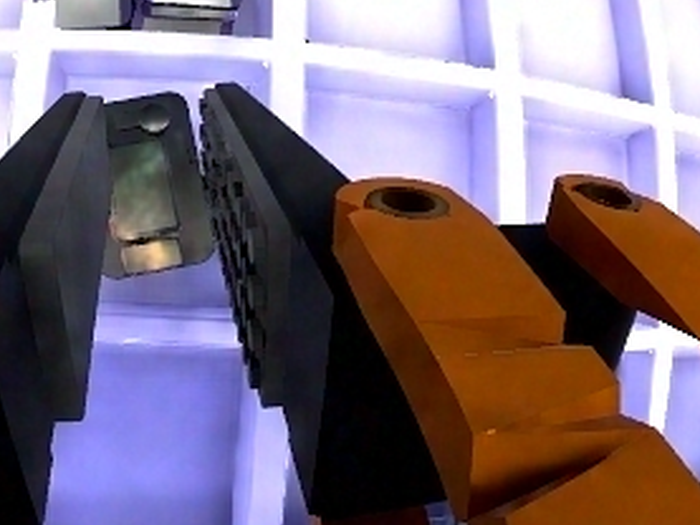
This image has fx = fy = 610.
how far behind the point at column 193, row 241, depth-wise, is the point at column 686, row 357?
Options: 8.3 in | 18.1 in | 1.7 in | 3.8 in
1.7 in
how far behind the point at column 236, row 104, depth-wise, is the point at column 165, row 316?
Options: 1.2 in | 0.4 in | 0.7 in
1.2 in
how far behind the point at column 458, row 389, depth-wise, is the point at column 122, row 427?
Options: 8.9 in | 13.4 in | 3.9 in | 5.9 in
3.9 in
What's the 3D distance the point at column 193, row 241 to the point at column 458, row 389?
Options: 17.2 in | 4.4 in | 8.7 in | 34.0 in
4.4 in
